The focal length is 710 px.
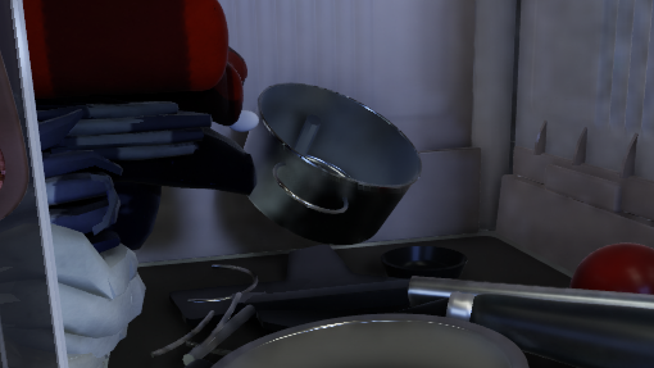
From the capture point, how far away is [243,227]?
409 mm

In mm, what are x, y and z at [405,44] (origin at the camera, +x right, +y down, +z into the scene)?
(44, -79, 416)

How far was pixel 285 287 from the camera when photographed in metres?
0.335

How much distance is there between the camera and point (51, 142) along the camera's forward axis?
0.201 meters

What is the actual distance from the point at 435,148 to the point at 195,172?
22.5 centimetres

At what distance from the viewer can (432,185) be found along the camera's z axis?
1.416 feet

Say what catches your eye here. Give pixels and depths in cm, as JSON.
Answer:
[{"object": "small dark pan", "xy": [340, 178], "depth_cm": 30.5}]

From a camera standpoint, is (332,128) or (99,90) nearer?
(99,90)

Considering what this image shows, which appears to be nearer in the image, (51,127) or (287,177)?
(51,127)

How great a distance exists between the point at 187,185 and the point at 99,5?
6.7cm

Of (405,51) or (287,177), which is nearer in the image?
(287,177)

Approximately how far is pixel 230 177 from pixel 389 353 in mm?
82

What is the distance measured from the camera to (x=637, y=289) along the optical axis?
0.854 ft

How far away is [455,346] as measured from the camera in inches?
8.98

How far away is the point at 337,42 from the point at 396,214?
10.7 centimetres

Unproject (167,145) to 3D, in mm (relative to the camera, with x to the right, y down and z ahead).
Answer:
(-51, -12, 222)

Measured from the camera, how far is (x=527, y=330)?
0.231 metres

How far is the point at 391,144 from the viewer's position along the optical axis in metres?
0.371
